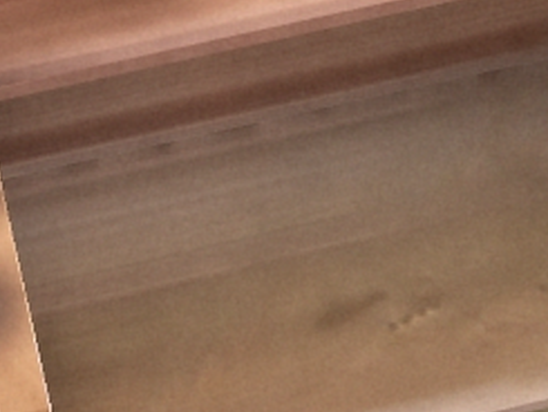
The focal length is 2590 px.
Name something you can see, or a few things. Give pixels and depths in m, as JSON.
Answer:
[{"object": "reddish wooden box", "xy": [323, 90], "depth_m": 0.364}]

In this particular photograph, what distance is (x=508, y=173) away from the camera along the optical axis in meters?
0.357

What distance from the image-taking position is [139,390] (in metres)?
0.336

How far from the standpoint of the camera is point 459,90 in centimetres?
36.8

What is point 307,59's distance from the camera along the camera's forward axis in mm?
359

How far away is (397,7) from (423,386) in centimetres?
5.1

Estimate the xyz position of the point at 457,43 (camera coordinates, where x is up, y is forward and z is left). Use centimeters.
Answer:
(2.3, 36.4, -2.6)

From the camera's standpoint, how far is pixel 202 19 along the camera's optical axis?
315 millimetres

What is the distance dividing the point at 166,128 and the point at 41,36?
4.9cm

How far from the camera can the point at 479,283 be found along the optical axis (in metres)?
0.344

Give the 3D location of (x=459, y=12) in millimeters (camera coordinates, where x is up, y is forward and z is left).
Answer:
(27, 360, -26)

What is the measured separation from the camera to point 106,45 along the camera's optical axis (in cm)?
31.2

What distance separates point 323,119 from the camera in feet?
1.198

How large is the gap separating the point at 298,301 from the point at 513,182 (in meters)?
0.036

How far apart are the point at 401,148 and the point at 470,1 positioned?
23 millimetres
